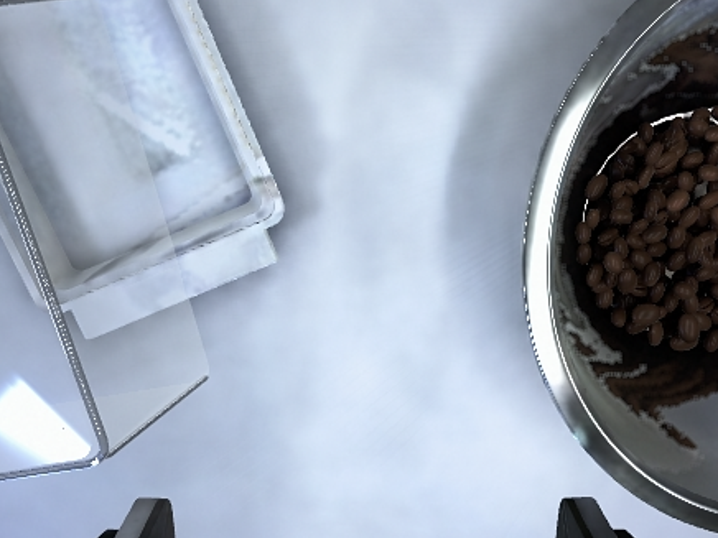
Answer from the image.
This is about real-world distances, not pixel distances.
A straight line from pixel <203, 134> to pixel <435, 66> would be 9.7 centimetres long.
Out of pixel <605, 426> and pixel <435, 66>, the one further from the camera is pixel <435, 66>.
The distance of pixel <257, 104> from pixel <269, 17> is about 3.4 centimetres.
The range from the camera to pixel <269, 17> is 23.9 centimetres.
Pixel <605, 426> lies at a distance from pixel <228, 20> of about 19.9 centimetres.
